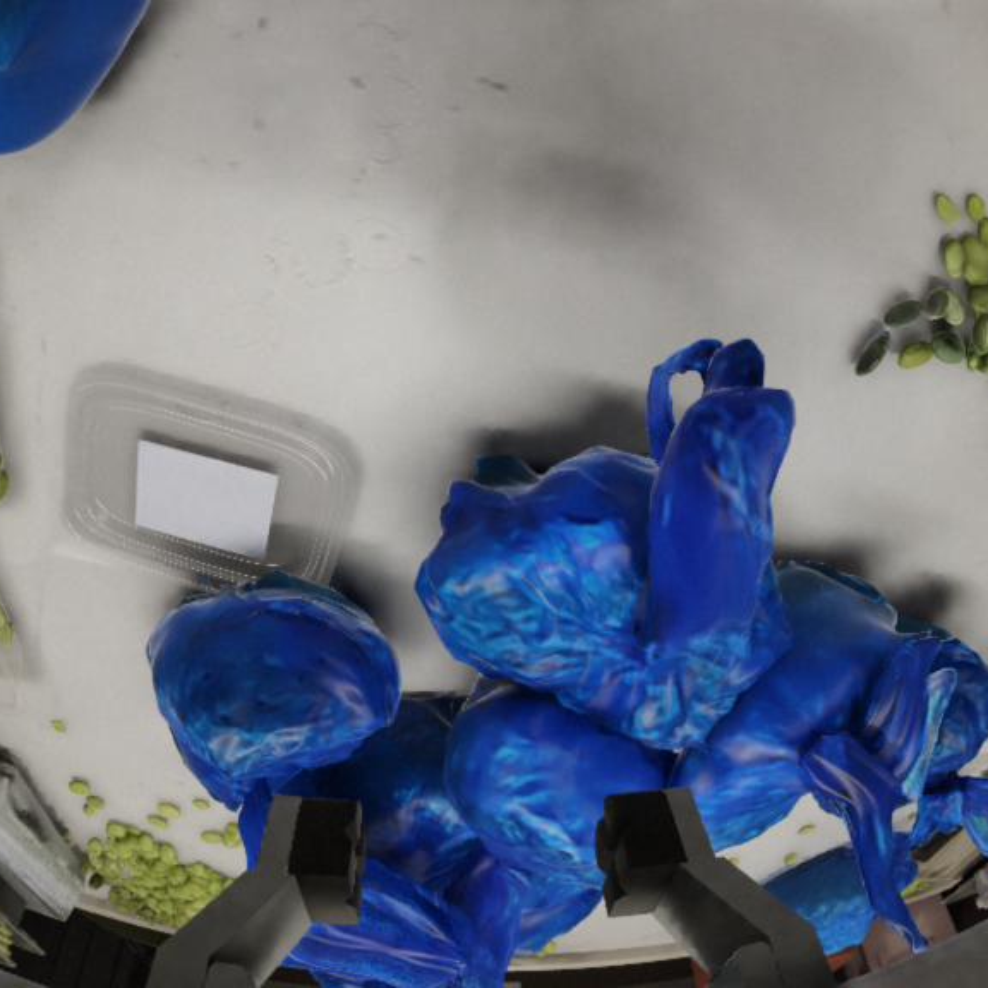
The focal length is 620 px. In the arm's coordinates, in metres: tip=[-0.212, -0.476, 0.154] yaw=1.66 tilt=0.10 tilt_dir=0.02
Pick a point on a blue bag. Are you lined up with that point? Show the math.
Blue bag: pixel (656, 566)
Going straight down, the gripper lands at: (458, 376)
Gap right in the image ≈ 0.062 m
Gap up in the image ≈ -0.020 m
Image right, in the arm's axes = (cos(yaw), sin(yaw)) = (cos(1.66), sin(1.66)) = (-0.089, 0.996)
Image up, in the arm's axes = (-sin(yaw), cos(yaw)) = (-0.996, -0.089)
Move = gap right × image right + gap up × image up = 0.062 × (-0.089, 0.996) + (-0.020) × (-0.996, -0.089) = (0.014, 0.064) m
Target = tip + move = (-0.212, -0.476) + (0.014, 0.064) = (-0.198, -0.412) m
Length of the move = √(0.014² + 0.064²) = 0.066 m
Lined up (within 0.02 m)? 0.066 ≥ 0.02, so no
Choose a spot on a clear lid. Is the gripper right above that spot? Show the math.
Clear lid: pixel (146, 484)
Going straight down, the gripper lands at: (458, 376)
Gap right in the image ≈ -0.168 m
Gap up in the image ≈ -0.054 m
Image right, in the arm's axes = (cos(yaw), sin(yaw)) = (cos(1.66), sin(1.66)) = (-0.089, 0.996)
Image up, in the arm's axes = (-sin(yaw), cos(yaw)) = (-0.996, -0.089)
Move = gap right × image right + gap up × image up = -0.168 × (-0.089, 0.996) + (-0.054) × (-0.996, -0.089) = (0.069, -0.163) m
Target = tip + move = (-0.212, -0.476) + (0.069, -0.163) = (-0.143, -0.639) m
Length of the move = √(0.069² + (-0.163)²) = 0.177 m
Lined up (within 0.02 m)? 0.177 ≥ 0.02, so no
